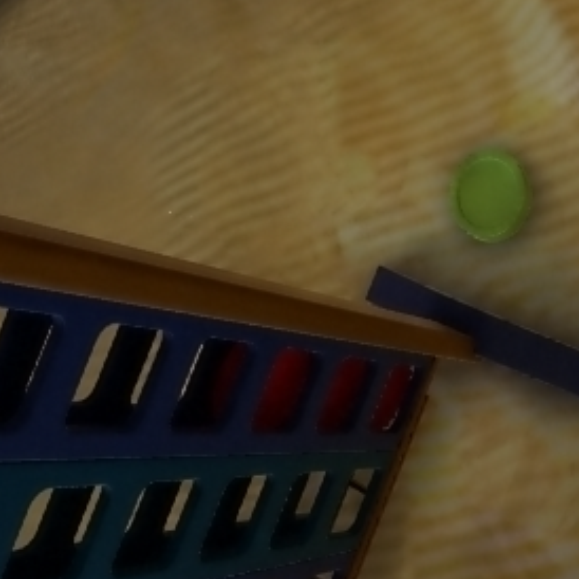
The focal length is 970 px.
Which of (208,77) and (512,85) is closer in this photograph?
(512,85)

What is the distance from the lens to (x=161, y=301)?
20.2 cm

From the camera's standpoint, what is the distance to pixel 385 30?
0.382 m

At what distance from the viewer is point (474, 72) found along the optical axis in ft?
1.192

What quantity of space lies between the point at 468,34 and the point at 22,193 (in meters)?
0.233

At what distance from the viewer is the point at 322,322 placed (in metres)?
0.254

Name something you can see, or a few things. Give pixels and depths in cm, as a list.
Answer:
- green disc (476, 195): 35.5 cm

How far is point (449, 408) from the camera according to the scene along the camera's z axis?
365mm

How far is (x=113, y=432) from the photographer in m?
0.208

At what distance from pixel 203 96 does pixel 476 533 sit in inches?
8.30

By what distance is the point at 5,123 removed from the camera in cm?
50.3

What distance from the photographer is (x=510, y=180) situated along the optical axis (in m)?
0.347

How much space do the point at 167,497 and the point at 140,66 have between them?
0.799ft

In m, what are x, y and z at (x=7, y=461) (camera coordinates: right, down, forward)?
(-0.052, 0.031, 0.188)

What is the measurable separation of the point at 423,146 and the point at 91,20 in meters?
0.192

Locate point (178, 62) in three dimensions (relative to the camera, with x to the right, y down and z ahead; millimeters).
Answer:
(-49, -101, 427)
